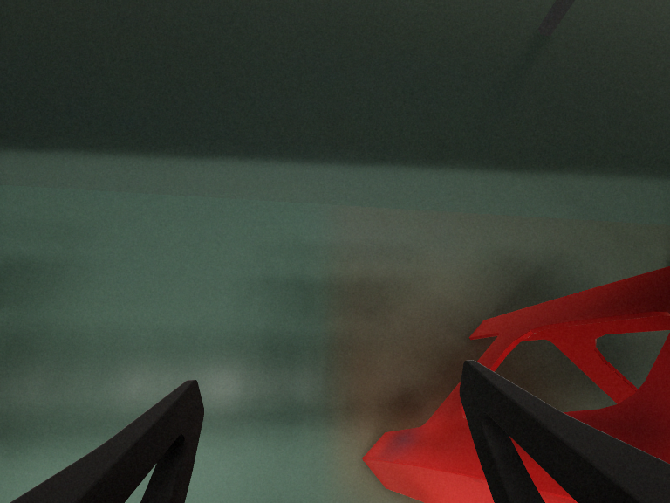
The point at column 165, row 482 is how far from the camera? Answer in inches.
3.5 inches

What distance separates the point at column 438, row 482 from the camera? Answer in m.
0.398 metres

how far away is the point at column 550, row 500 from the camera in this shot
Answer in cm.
25.2 centimetres

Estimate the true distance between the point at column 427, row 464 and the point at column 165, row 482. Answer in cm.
40.1 centimetres

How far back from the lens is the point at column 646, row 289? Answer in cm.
37.6 centimetres

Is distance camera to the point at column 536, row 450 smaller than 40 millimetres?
No

